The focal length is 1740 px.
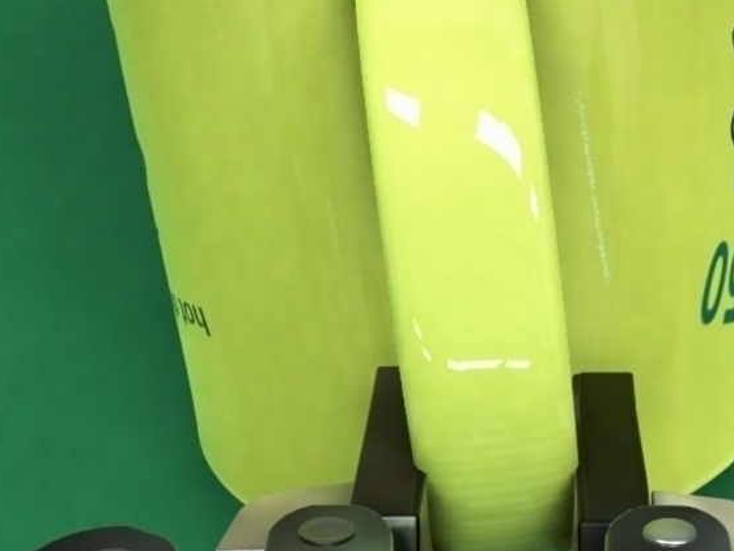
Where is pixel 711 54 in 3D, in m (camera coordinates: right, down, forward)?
(0.040, -0.026, 0.203)

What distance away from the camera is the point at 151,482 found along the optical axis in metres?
0.285

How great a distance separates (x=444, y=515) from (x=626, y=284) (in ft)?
0.149

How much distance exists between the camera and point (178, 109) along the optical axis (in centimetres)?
20.8

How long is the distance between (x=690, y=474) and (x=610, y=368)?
2.3cm

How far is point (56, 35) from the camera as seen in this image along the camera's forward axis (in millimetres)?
322

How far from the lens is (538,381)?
165mm

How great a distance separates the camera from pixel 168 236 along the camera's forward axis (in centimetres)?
22.6

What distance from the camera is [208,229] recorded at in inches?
8.43

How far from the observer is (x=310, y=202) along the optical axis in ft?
0.660

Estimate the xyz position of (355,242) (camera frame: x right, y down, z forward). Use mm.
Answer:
(-1, -4, 202)

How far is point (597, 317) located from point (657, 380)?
0.014m

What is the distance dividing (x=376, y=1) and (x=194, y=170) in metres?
0.050

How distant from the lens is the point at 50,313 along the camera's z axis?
29.9 cm

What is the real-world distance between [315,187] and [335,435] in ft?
0.112

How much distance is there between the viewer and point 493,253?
16.2cm

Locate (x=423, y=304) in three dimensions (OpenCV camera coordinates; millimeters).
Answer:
(5, 3, 163)
